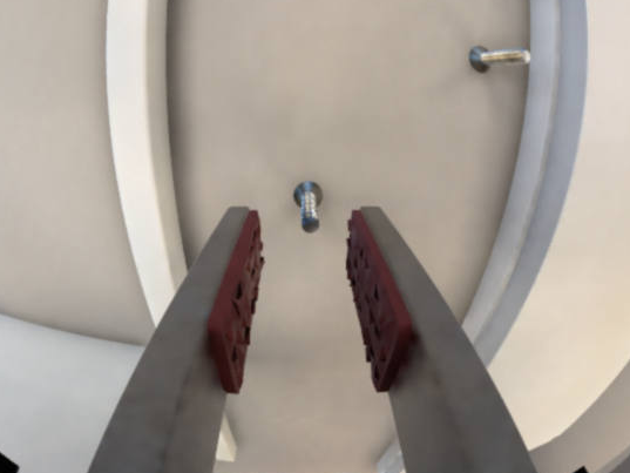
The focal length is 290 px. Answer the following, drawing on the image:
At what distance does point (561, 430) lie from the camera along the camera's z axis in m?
0.20

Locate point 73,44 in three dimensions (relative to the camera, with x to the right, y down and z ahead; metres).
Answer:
(-0.091, -0.075, 0.067)

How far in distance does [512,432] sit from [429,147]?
0.09m

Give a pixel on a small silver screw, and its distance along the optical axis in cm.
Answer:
(482, 58), 7.6 cm

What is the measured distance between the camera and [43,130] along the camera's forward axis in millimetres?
81

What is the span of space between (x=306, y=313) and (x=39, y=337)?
177 millimetres

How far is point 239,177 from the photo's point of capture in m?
0.10

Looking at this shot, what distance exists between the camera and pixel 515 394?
0.428 ft

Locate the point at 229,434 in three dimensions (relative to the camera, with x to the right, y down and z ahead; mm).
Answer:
(-60, 145, 174)

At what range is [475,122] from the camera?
0.300 ft

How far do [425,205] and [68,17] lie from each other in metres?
0.16

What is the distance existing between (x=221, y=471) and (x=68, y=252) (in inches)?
10.99

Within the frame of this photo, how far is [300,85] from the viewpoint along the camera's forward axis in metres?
0.09

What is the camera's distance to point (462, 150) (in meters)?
0.10

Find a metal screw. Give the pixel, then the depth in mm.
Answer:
(303, 193), 98 mm

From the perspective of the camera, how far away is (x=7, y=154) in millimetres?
82

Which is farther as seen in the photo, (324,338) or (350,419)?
(350,419)

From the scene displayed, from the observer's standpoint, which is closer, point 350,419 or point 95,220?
point 95,220

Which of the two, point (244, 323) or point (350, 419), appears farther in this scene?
point (350, 419)
